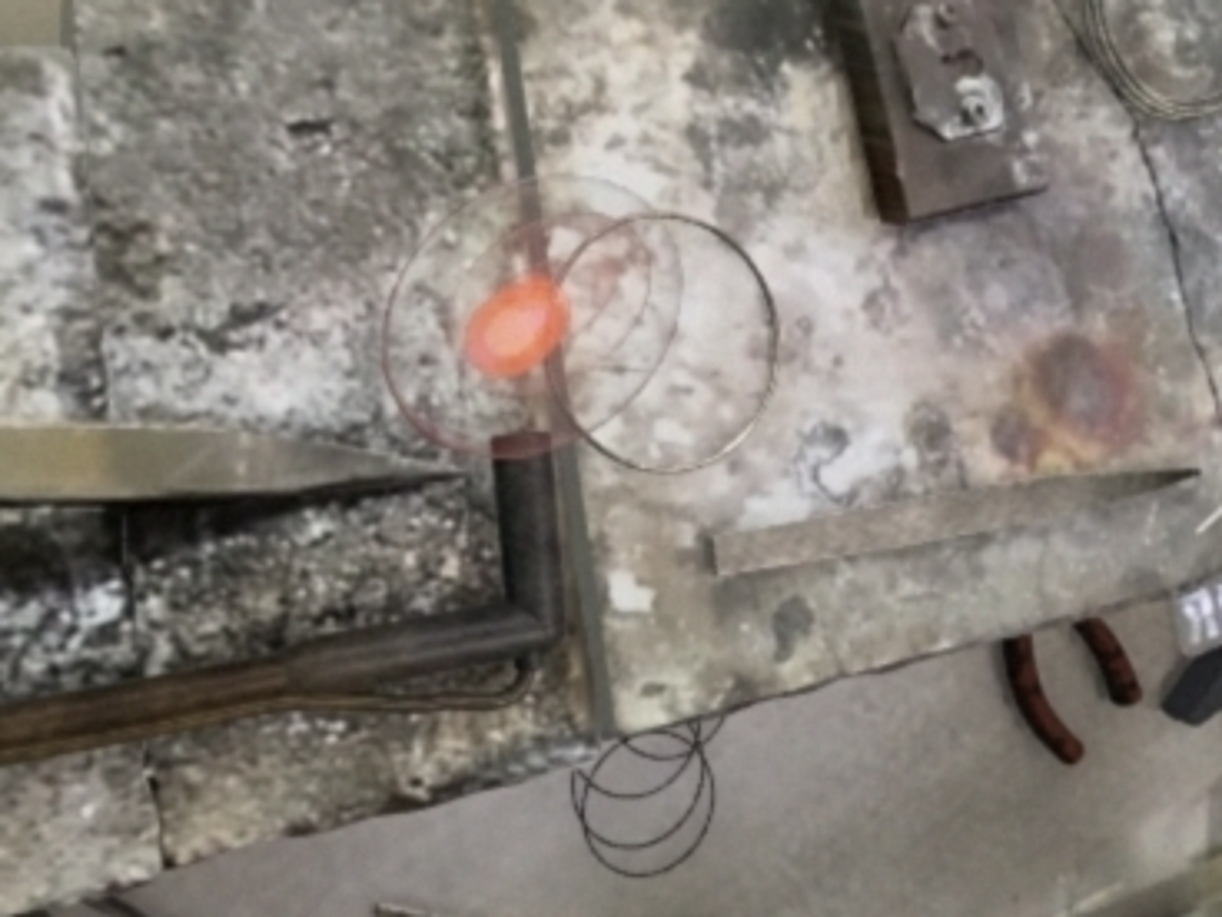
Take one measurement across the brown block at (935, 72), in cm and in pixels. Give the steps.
Physical span ≈ 4.7 cm
Opposite edges: (850, 91), (1022, 53)
Span in the image = √((1022 − 850)² + (91 − 53)²) = 176 px
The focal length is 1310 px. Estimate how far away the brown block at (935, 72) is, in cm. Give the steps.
Distance from the camera = focal length × physical span / span in the image = 1310 × 4.7 / 176 = 35.0 cm
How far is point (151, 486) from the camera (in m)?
0.265
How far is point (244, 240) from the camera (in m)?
0.284
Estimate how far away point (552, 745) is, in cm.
30.9
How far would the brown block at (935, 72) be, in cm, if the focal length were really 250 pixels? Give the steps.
Distance from the camera = focal length × physical span / span in the image = 250 × 4.7 / 176 = 6.7 cm
